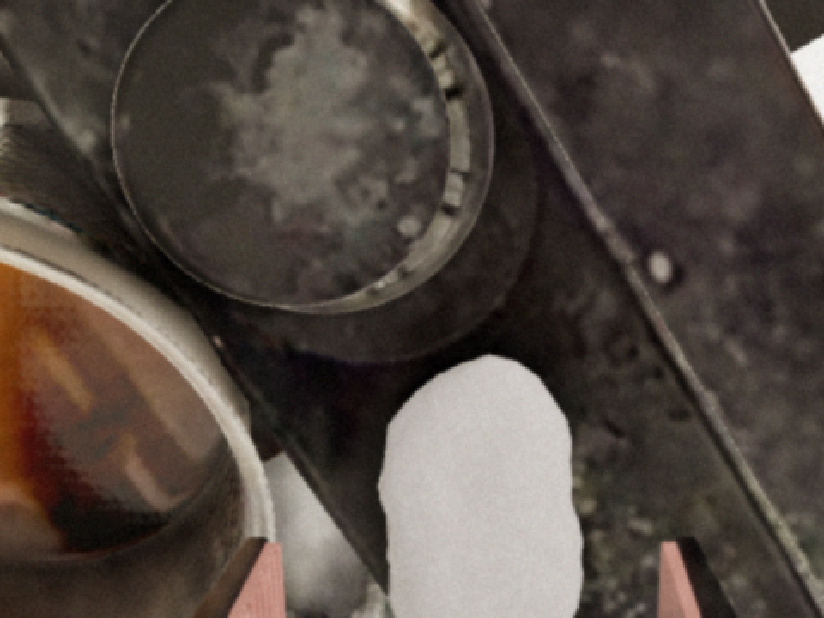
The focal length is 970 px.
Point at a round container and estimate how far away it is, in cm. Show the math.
Position in the image: (280, 174)
Opposite edges: (113, 153), (451, 153)
Apparent size = 451 - 113 = 338 px
Physical size: about 6.9 cm
Distance from the camera = focal length * physical size / apparent size = 970 * 6.9 / 338 = 19.8 cm
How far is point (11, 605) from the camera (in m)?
0.288
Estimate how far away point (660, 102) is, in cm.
19.5
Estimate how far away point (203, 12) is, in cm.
19.3
